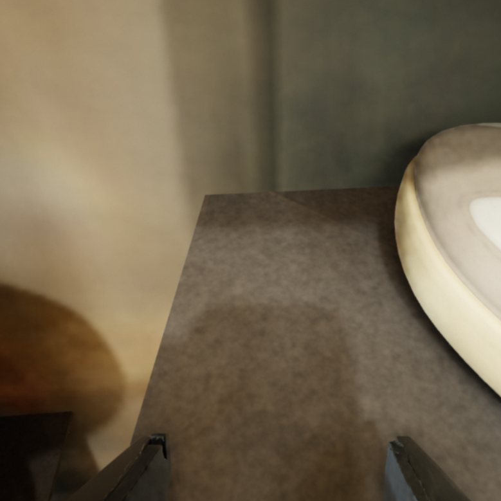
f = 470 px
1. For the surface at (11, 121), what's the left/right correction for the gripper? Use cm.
Left by 8.8 centimetres
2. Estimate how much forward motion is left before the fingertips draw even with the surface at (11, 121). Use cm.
~8.1 centimetres
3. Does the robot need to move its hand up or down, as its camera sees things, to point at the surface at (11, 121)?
Up
